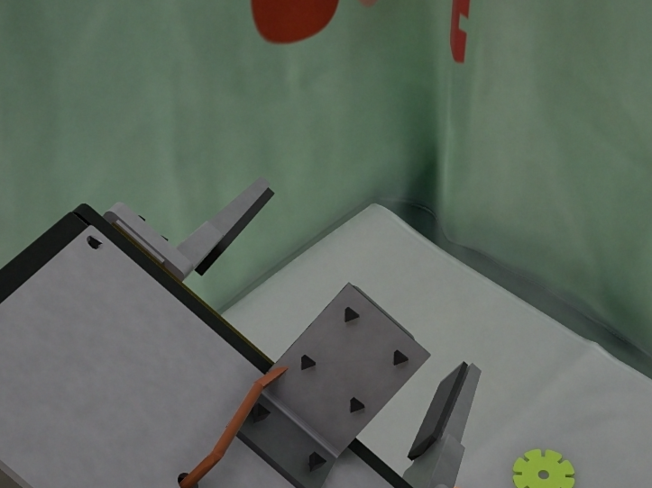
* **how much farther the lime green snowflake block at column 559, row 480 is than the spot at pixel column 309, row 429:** 35.0 centimetres.
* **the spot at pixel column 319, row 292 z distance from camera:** 77.2 centimetres.
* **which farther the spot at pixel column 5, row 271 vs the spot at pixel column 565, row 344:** The spot at pixel column 565, row 344.
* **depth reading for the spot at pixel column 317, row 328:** 31.1 centimetres.
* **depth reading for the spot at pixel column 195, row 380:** 30.5 centimetres.
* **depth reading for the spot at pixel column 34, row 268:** 29.6 centimetres.
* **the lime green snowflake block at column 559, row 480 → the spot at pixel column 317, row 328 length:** 38.9 centimetres.
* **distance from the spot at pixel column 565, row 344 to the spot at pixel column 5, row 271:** 49.3 centimetres.
